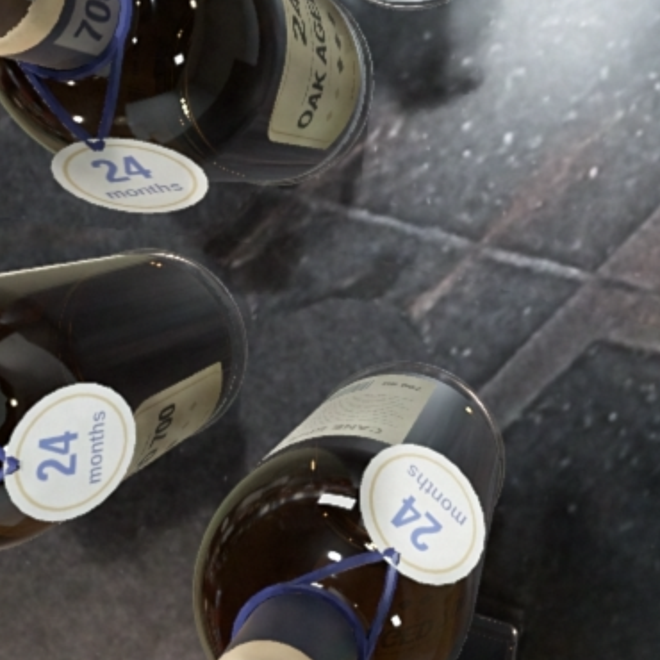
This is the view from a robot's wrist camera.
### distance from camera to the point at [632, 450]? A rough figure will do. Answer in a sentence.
The camera is 39 cm from the point at [632, 450].

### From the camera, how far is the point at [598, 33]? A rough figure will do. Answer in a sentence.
I'd say 37 cm.

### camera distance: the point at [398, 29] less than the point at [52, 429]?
no

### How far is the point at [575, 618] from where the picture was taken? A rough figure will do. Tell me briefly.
Looks like 42 cm.

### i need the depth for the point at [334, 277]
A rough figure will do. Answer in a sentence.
I'd say 42 cm.

